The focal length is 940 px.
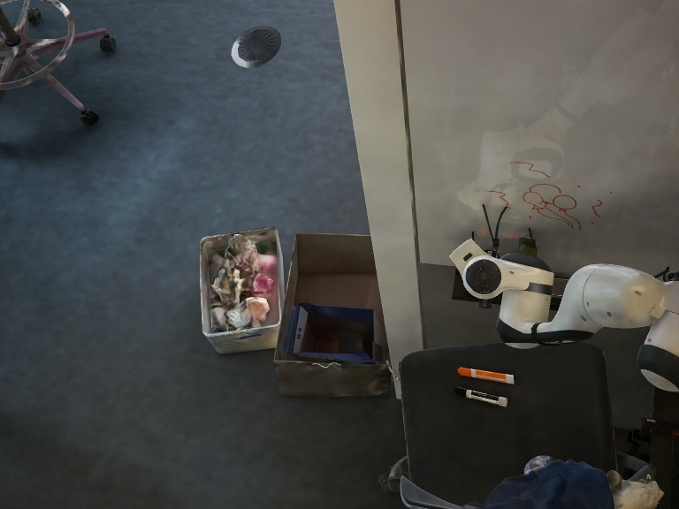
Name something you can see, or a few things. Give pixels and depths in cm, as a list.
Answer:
- orange marker [479,375]: 221.9 cm
- open rectangular container [235,315]: 307.3 cm

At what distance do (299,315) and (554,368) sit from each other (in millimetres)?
948

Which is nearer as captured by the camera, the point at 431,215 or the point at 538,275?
the point at 538,275

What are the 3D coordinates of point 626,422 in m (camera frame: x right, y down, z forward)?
(0.869, 0.510, 2.847)

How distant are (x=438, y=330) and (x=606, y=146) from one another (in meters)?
0.93

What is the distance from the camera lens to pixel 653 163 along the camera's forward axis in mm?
1734

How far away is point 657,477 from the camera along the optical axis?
202.6 centimetres

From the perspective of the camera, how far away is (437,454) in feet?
7.01

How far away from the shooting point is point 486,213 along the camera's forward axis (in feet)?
6.37

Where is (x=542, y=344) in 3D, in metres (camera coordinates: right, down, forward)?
(0.386, 0.171, 1.788)

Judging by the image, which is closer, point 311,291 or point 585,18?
point 585,18

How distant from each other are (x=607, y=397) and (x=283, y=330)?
113.4 centimetres

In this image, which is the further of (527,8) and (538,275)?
(538,275)

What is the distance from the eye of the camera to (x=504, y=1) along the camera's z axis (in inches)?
57.26

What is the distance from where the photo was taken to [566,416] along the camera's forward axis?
2.15m

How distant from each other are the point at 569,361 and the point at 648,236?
0.41 m

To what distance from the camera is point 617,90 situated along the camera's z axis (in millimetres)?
1583

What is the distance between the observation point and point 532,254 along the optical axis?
1991mm
